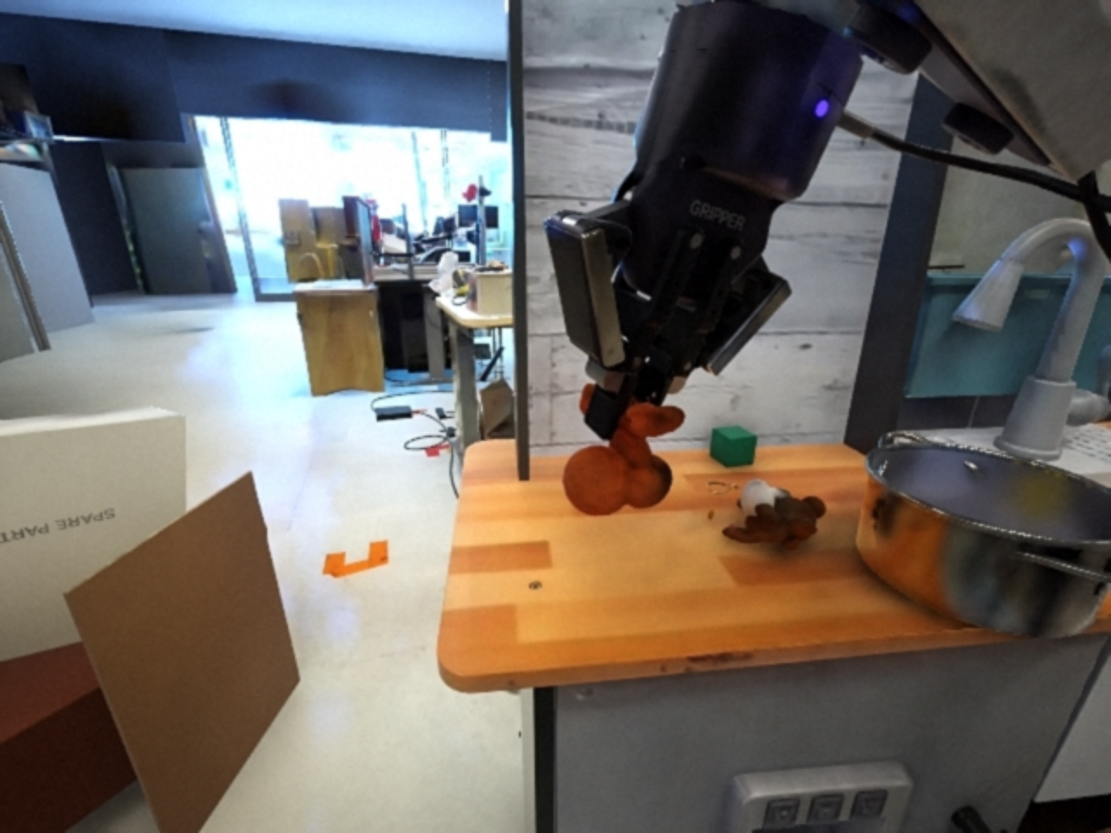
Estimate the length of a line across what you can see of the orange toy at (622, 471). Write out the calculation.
True span ~ 6.8 cm
Edge pixels: (583, 511), (683, 411)
Apparent span = sqrt((683 - 583)**2 + (511 - 411)**2) = 141 px
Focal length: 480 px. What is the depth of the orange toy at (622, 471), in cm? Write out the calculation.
Distance = focal length * true span / apparent span = 480 * 6.8 / 141 = 23.1 cm
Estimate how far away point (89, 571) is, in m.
0.676
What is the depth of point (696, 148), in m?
0.175
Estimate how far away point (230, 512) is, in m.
0.715
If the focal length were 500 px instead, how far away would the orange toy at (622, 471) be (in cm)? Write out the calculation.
Distance = focal length * true span / apparent span = 500 * 6.8 / 141 = 24.1 cm
